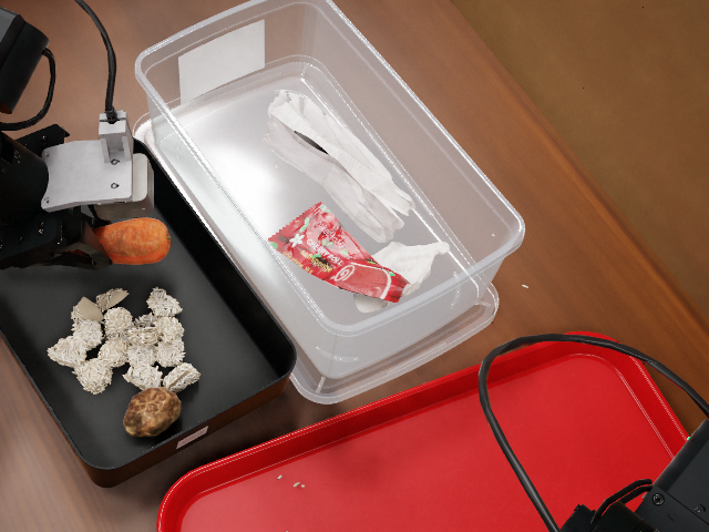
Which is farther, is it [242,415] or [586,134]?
[586,134]

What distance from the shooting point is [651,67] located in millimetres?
1195

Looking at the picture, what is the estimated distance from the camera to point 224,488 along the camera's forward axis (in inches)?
44.46

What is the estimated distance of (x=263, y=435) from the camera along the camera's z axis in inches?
45.78

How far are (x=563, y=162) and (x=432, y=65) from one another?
15.4 centimetres

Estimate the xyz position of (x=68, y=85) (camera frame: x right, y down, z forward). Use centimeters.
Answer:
(-25.4, -15.9, 133.6)

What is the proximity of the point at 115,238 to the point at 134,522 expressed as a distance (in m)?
0.224

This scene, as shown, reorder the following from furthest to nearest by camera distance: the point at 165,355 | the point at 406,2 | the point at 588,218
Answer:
the point at 406,2
the point at 588,218
the point at 165,355

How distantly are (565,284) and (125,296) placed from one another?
1.201 feet

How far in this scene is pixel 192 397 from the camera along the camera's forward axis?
1172 millimetres

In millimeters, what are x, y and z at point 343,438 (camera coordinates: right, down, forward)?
(-8, 133, 1162)

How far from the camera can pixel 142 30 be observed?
1.380 metres

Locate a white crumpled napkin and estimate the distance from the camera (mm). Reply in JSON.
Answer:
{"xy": [331, 146], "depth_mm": 1256}

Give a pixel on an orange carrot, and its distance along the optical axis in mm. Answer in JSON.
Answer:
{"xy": [117, 237], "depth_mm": 1184}

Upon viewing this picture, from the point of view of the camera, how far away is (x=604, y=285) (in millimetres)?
1272

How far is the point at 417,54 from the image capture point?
1397 mm

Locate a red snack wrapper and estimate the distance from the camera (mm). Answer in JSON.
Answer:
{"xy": [317, 232], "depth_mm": 1249}

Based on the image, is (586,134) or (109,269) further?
(586,134)

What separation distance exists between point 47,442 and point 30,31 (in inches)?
12.19

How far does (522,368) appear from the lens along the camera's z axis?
1210mm
